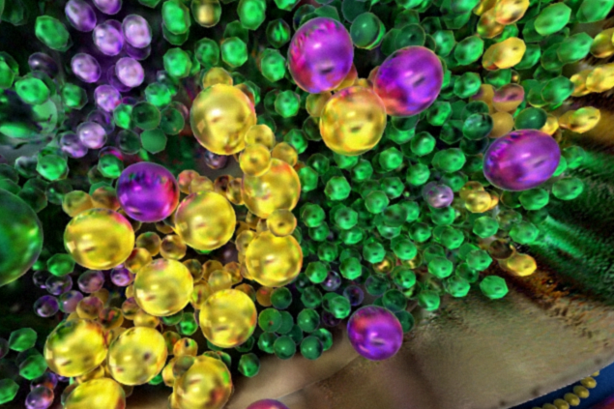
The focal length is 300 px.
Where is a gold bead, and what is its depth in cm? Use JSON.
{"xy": [155, 286], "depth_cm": 14.3}
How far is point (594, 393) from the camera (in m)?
0.269
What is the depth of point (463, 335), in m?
0.179
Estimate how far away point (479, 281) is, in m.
0.207
